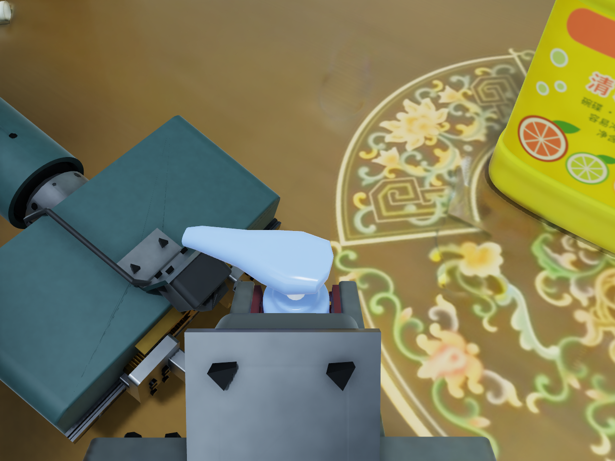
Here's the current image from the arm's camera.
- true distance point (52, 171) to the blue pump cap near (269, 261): 7.5 in
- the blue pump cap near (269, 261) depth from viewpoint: 5.3 in
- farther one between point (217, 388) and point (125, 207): point (125, 207)
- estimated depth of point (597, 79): 11.2 in
